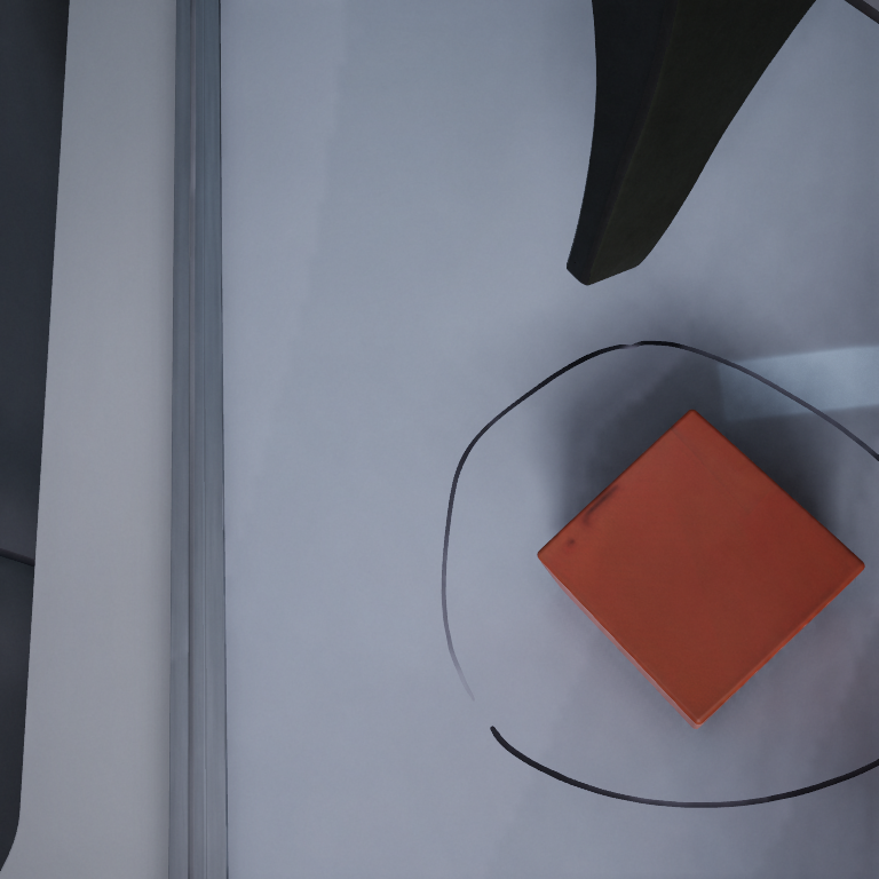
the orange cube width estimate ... 5 centimetres
